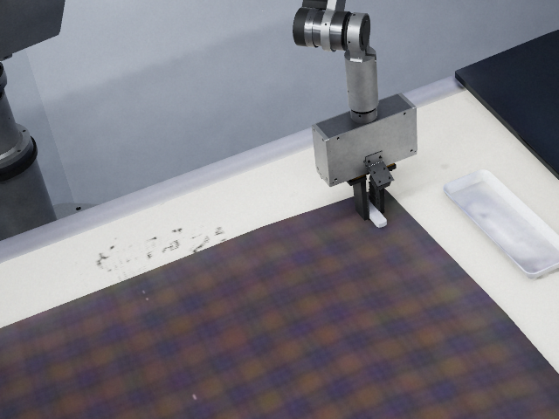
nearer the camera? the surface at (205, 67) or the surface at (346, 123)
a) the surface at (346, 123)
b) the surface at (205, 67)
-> a
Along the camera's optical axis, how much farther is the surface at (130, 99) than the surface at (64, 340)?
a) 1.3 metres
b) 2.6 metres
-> a
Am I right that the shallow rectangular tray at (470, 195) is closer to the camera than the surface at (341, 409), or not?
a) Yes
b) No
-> b
